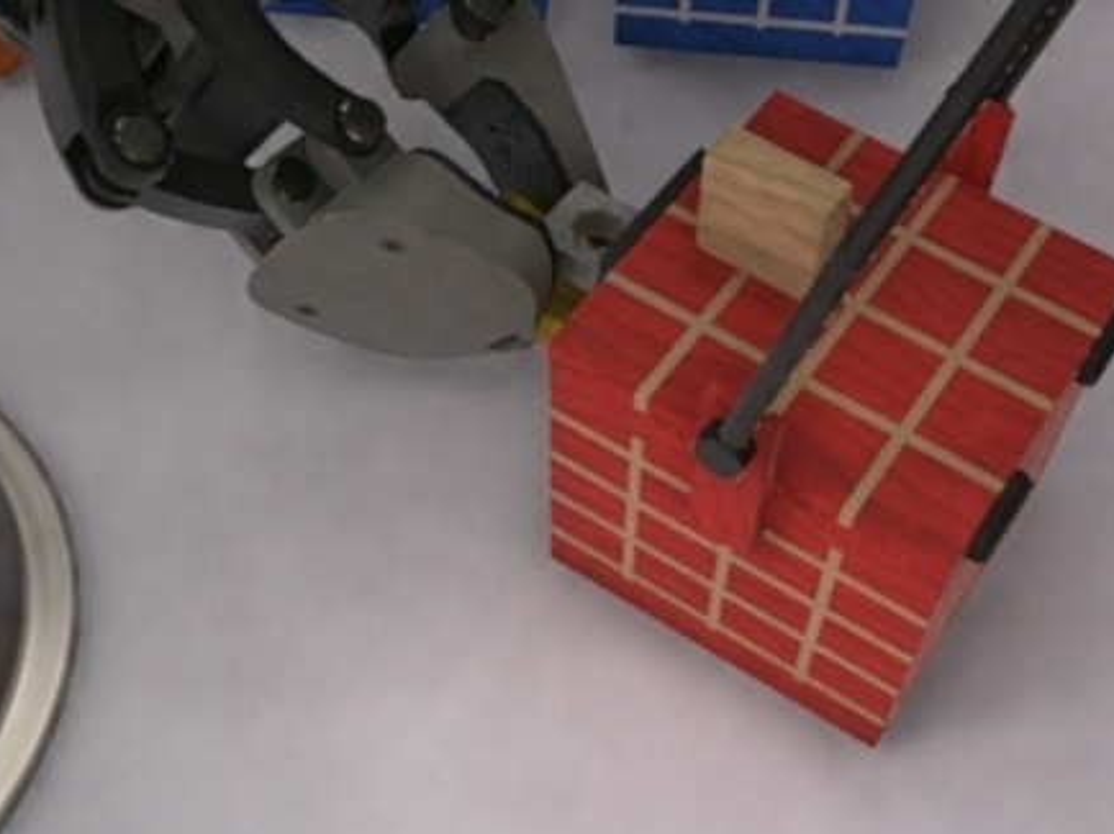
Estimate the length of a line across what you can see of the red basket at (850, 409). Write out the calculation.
Physical size ~ 10.5 cm
Edges: (771, 95), (908, 693)
Size in the image = sqrt((908 - 771)**2 + (693 - 95)**2) = 613 px
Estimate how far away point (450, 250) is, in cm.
25.0
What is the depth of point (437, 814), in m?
0.26
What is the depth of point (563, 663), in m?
0.28
